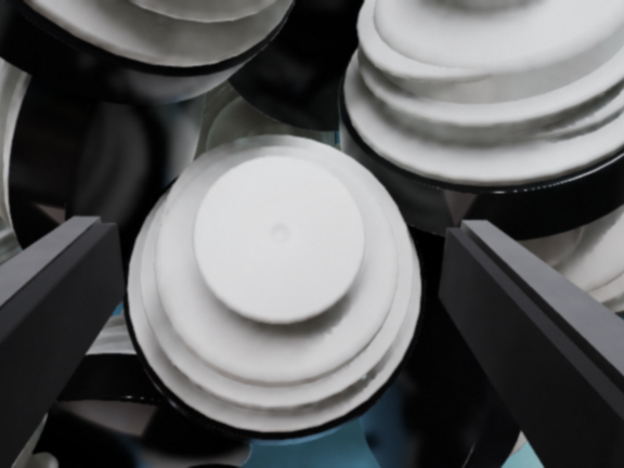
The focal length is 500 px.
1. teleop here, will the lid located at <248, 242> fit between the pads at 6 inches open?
Yes
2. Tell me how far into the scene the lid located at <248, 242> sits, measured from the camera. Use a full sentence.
The lid located at <248, 242> has a depth from the camera of 3.5 inches.
